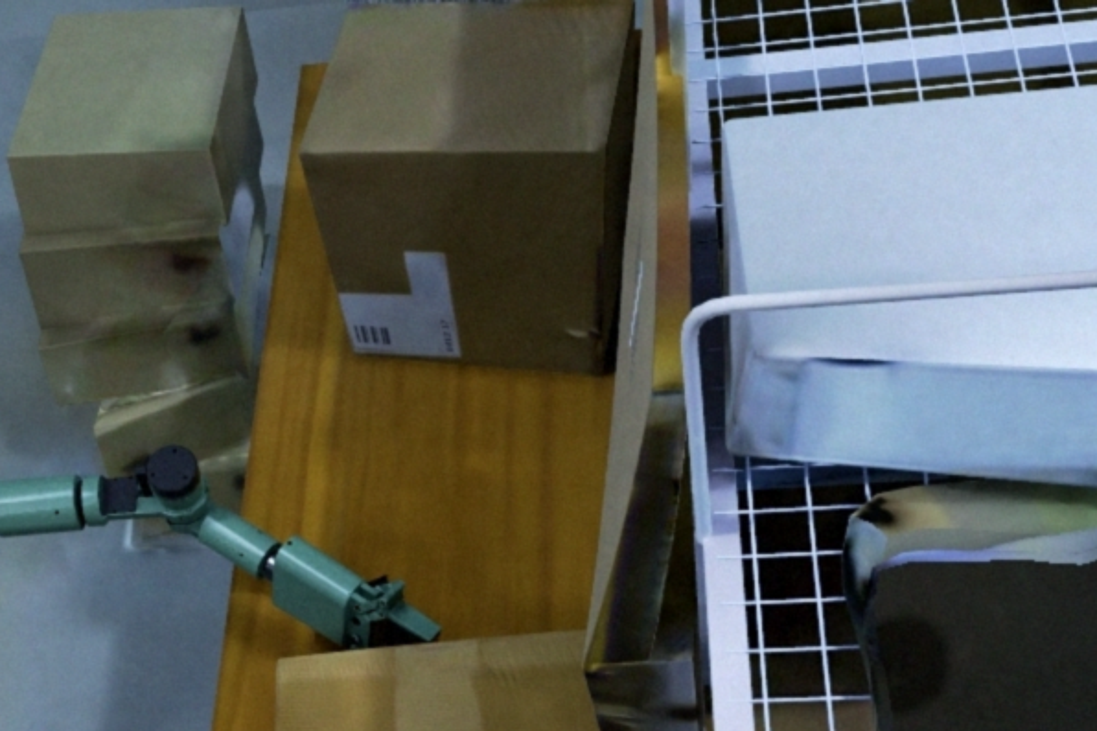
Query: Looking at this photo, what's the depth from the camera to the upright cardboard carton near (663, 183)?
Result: Roughly 4.7 feet
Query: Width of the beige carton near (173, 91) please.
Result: Roughly 1.3 feet
